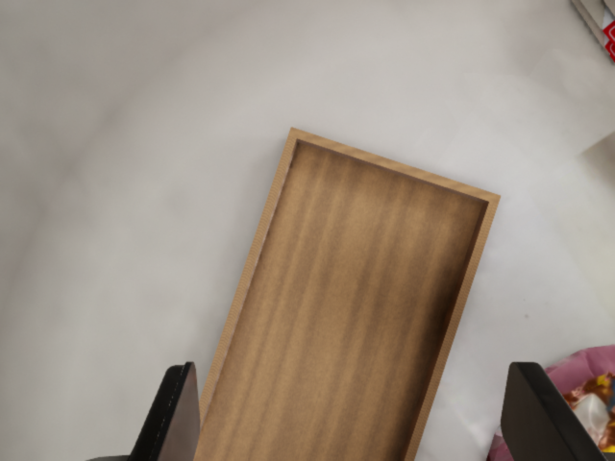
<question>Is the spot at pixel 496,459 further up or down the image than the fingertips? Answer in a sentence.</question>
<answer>The spot at pixel 496,459 is further down in the image.</answer>
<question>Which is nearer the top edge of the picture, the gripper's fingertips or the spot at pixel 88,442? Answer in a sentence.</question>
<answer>The gripper's fingertips are nearer the top of the picture than the spot at pixel 88,442.</answer>
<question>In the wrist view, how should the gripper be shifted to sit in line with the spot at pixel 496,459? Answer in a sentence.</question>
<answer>The planar move that aligns the end effector with the spot at pixel 496,459 is 15.4 cm right and 26.2 cm down.</answer>
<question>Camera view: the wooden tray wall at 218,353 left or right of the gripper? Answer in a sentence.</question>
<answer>The wooden tray wall at 218,353 lies to the gripper's left.</answer>
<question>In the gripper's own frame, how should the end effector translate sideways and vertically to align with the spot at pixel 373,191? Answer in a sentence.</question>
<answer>The alignment correction needed for the spot at pixel 373,191 in the end effector's frame is 4.8 cm right and 4.5 cm down.</answer>
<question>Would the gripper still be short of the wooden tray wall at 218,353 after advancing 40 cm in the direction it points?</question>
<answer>No.</answer>
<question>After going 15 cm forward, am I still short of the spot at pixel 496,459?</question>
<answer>Yes.</answer>
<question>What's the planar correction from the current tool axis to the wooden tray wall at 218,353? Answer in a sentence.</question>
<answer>The sideways and vertical offset from the gripper's axis to the wooden tray wall at 218,353 is 8.7 cm left and 17.1 cm down.</answer>
